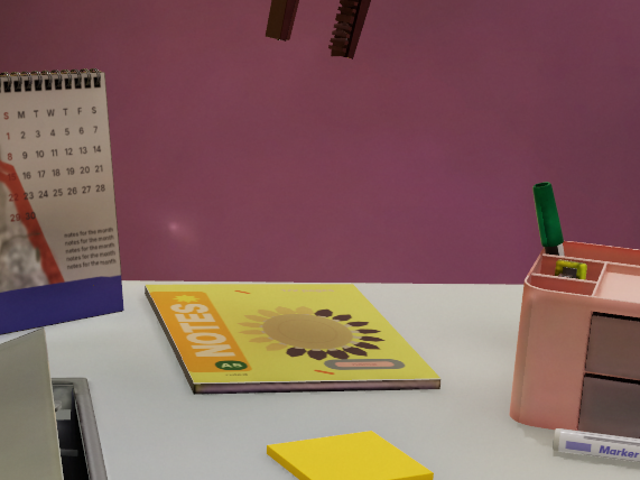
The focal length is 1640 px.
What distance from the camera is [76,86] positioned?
1244 mm

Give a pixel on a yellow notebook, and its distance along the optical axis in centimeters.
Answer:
(369, 353), 118.9 centimeters

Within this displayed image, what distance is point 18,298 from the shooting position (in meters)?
1.210

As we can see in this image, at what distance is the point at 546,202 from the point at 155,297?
0.329m

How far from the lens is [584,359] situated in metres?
1.067

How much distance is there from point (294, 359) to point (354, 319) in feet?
0.385

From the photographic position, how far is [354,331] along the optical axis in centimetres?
124.0

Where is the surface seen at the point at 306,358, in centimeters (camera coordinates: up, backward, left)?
(-8.4, -116.9, 1.0)

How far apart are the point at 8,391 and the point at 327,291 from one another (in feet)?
1.328

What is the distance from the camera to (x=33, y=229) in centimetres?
121.8

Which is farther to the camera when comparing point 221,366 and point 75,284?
point 75,284

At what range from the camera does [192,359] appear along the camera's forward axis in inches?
45.32

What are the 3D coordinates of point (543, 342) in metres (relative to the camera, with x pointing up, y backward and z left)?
(-0.067, -1.071, -0.147)

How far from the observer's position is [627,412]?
3.493ft

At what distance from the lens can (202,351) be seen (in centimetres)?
117.0

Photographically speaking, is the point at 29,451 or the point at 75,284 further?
the point at 75,284
